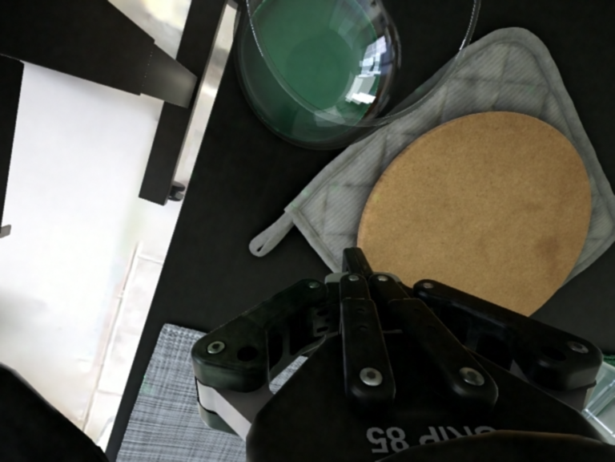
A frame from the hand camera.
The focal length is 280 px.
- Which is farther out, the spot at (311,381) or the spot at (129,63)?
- the spot at (129,63)
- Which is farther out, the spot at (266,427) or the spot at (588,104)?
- the spot at (588,104)
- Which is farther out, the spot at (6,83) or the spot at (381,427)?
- the spot at (6,83)
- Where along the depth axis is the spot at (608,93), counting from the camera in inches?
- approx. 8.4 inches
